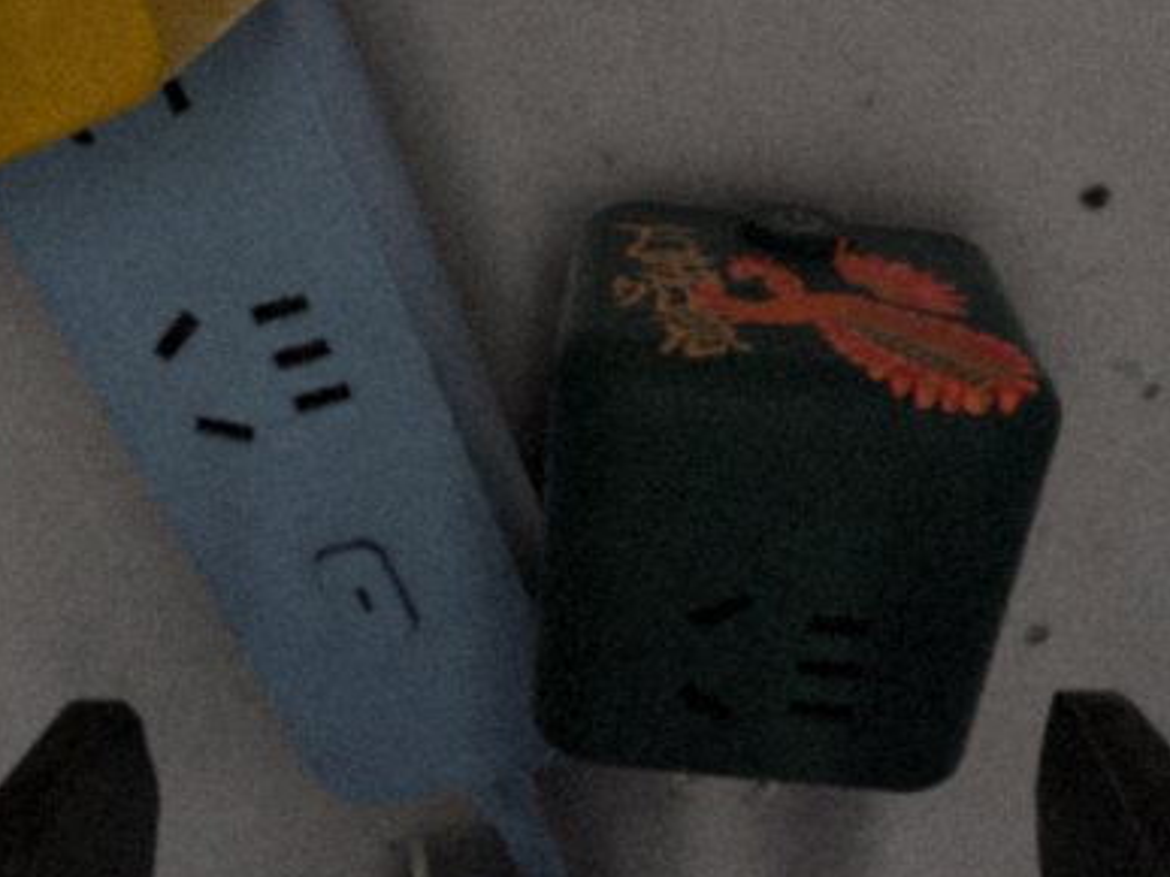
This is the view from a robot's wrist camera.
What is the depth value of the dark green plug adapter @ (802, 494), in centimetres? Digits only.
15.8
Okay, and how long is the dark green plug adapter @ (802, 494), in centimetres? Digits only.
8.2
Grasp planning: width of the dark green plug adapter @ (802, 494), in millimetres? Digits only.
55
